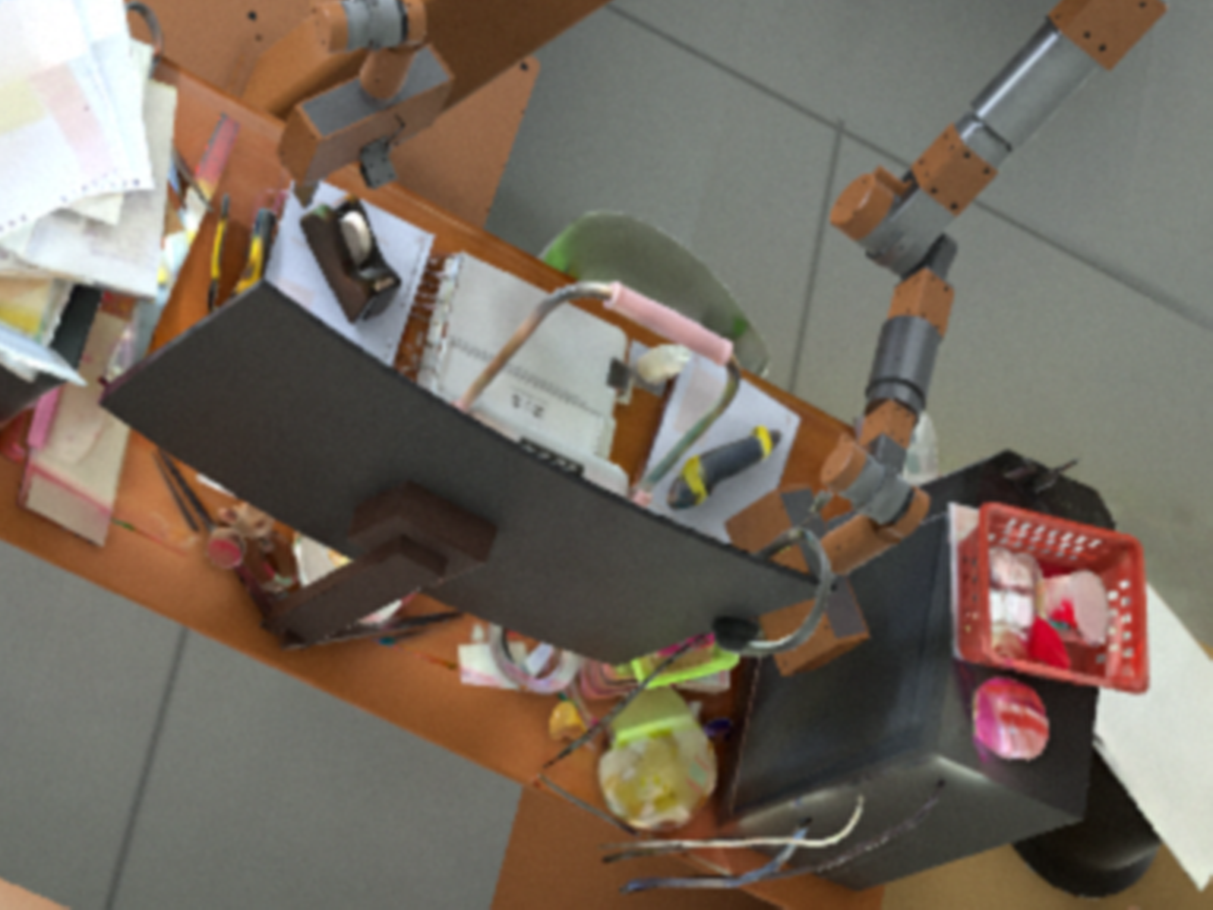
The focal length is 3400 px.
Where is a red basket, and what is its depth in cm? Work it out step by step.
Location: (1113, 557)
Endpoints: (957, 577), (1145, 616)
Span in pixels = sqrt((1145 - 957)^2 + (616 - 577)^2) = 192 px
Physical span: about 18.4 cm
Distance from the camera = focal length * physical span / span in pixels = 3400 * 18.4 / 192 = 325.8 cm
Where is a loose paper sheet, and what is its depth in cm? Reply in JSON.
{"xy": [17, 93], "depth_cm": 297.7}
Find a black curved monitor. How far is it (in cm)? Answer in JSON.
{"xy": [307, 431], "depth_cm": 298.2}
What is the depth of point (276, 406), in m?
2.963
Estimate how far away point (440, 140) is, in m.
4.152
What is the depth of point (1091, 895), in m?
3.629
